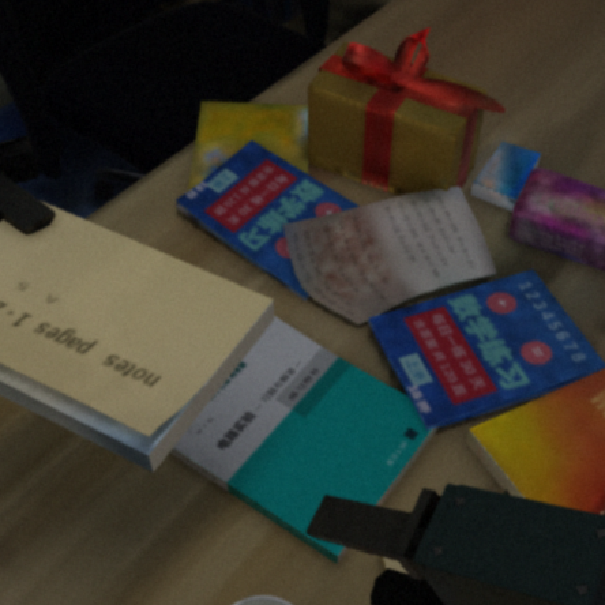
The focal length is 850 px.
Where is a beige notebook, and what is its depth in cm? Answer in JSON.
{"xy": [74, 312], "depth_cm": 53.0}
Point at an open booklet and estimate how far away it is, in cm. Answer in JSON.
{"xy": [387, 267], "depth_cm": 100.3}
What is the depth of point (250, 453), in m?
0.84
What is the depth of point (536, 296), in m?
0.97
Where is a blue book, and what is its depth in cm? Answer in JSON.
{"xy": [484, 367], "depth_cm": 90.6}
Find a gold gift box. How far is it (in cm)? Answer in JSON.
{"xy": [361, 138], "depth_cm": 107.6}
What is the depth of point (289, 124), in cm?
118.0
